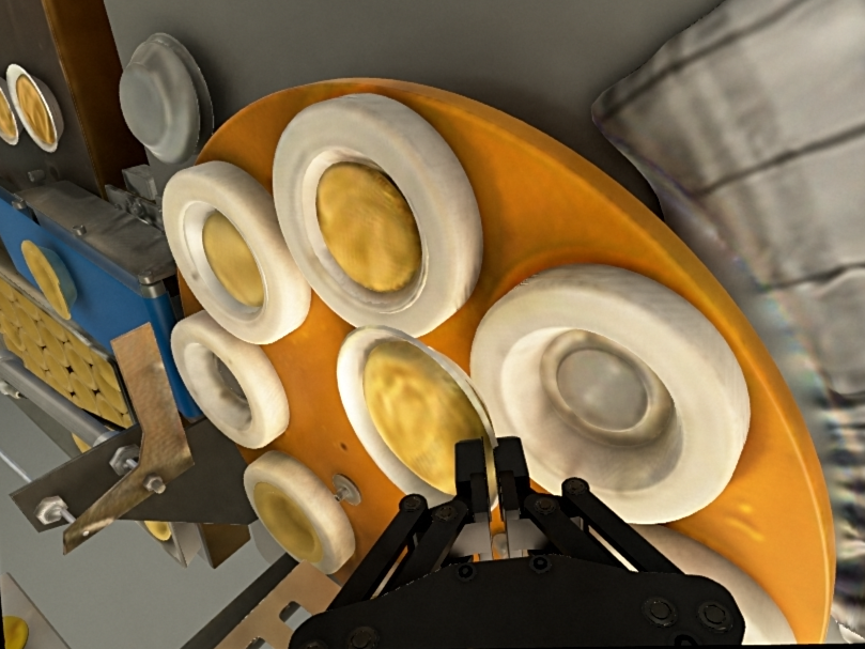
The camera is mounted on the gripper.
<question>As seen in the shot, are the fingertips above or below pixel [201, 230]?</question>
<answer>below</answer>
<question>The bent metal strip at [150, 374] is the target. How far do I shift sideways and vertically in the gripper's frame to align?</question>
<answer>8.3 inches to the left, then 3.8 inches down</answer>
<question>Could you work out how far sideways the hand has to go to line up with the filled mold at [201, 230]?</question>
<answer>5.9 inches to the left</answer>
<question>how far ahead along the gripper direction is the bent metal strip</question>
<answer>7.5 inches</answer>
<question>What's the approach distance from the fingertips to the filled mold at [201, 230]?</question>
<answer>7.1 inches</answer>
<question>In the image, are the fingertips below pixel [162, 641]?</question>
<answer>no</answer>
